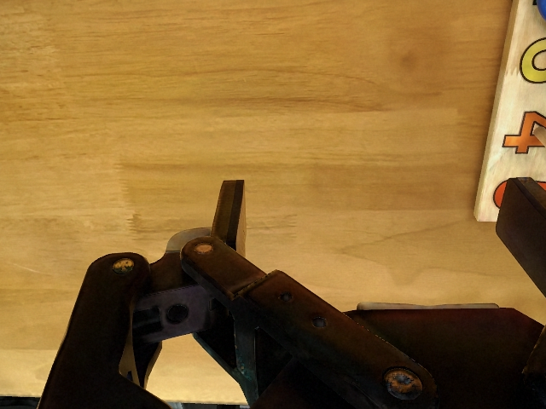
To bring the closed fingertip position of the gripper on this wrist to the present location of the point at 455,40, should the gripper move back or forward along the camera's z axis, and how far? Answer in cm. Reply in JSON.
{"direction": "forward", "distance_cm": 12.2}

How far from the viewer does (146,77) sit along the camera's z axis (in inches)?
12.67

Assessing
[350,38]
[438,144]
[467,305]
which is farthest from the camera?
[438,144]

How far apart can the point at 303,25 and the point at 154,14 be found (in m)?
0.094

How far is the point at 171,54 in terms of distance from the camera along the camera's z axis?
1.025 feet

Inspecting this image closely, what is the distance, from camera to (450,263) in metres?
0.374

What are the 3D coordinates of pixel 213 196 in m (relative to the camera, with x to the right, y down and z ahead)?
(-0.045, -0.006, 0.363)

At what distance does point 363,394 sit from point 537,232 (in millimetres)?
90

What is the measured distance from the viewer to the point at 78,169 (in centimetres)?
36.1

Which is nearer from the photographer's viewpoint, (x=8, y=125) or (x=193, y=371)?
(x=8, y=125)

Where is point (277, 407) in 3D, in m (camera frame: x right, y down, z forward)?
(0.001, 0.034, 0.080)

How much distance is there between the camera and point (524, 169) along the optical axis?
0.319 m

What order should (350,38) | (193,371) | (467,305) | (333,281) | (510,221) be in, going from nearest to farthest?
(467,305) < (510,221) < (350,38) < (333,281) < (193,371)

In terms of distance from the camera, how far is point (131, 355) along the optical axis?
3.77 inches

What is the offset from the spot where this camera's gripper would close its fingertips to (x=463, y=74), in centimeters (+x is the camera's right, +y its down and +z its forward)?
(8.7, -7.6, 13.2)

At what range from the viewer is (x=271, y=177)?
351mm

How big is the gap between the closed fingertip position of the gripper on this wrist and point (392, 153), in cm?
17.2

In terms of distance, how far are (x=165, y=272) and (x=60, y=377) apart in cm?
3.8

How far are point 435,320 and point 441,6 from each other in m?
0.245

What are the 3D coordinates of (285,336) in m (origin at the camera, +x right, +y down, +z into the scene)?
(0.002, 0.024, 0.087)

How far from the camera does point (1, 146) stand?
35.8 centimetres

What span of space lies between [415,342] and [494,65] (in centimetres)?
26.1

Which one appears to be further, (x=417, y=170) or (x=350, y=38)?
(x=417, y=170)

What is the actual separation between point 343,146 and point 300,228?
0.246 ft

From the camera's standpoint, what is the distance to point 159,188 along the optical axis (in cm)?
36.4

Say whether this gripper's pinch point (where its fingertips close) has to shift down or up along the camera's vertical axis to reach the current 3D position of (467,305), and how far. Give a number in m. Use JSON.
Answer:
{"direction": "down", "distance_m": 0.027}
